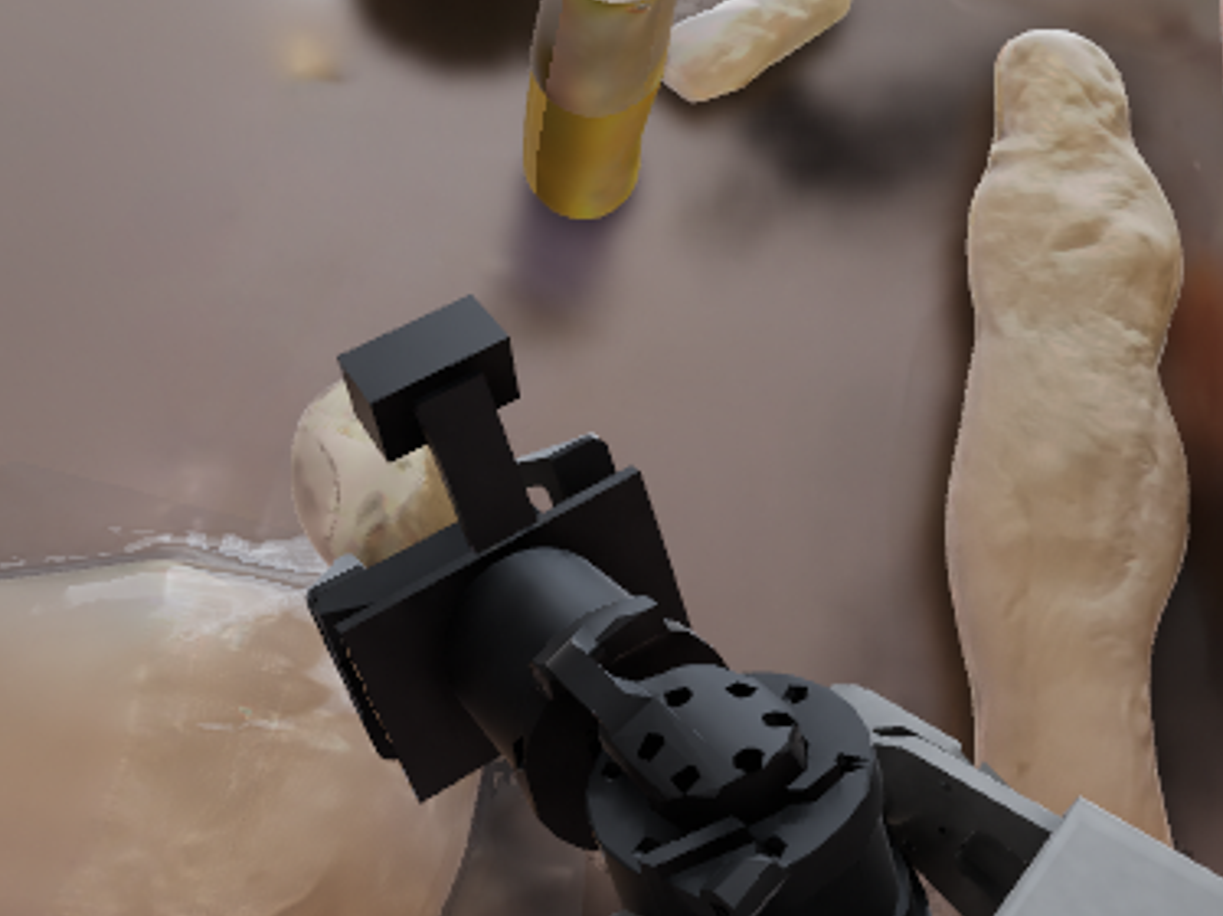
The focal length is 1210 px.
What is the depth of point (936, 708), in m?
0.596
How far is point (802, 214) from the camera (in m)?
0.701
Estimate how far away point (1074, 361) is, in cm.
63.3
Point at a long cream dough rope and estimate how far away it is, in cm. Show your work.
Location: (1041, 279)
Opposite edges: (958, 432), (1179, 442)
Apparent size = sqrt((1179 - 958)**2 + (442 - 432)**2) = 221 px
True size ~ 11.4 cm
Depth = focal length * true size / apparent size = 1210 * 11.4 / 221 = 62.4 cm
